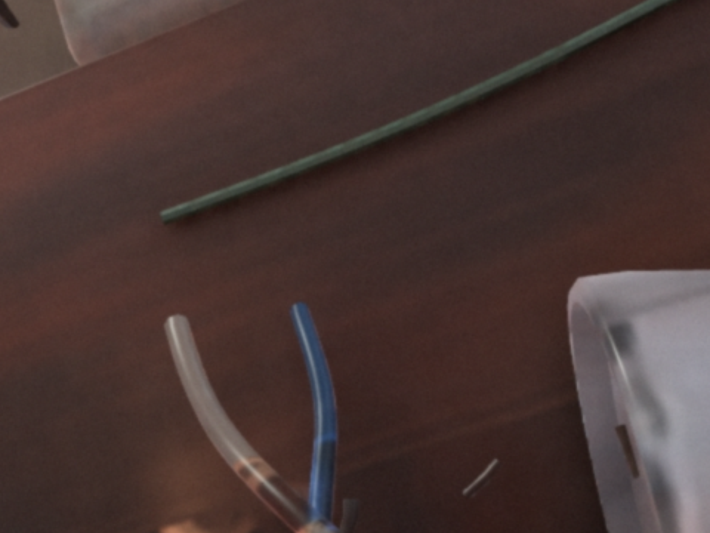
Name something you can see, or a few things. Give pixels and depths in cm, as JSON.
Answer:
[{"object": "green wire", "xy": [549, 59], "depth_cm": 18.8}]

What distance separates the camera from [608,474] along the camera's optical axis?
0.542 feet

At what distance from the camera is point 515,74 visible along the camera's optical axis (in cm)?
18.8

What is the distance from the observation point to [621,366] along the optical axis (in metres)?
0.122

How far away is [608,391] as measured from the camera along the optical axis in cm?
16.2

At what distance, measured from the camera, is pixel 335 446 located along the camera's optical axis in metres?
0.160

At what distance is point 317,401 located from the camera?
0.165 m

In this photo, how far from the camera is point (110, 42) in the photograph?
35.20 inches

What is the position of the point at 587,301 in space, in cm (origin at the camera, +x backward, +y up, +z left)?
(-13.2, -0.3, -2.4)

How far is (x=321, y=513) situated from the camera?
15.2 cm
